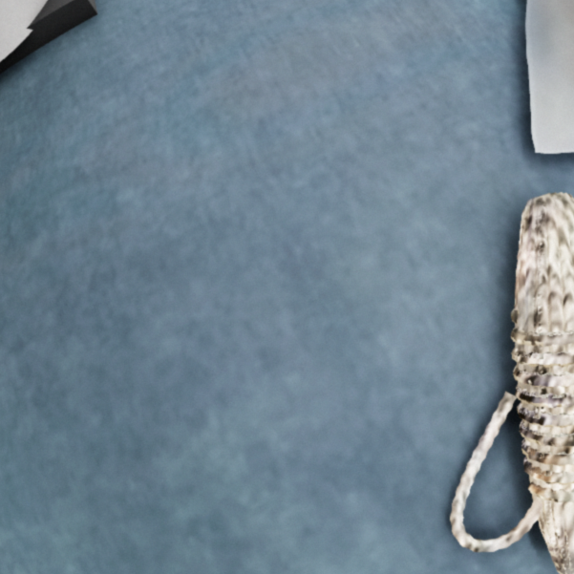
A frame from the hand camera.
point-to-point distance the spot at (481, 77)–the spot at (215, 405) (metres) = 0.24
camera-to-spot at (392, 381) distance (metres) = 0.23
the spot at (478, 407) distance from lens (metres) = 0.23
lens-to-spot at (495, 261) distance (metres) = 0.24
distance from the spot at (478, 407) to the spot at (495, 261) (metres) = 0.08
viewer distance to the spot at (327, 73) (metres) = 0.27
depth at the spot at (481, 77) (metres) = 0.25
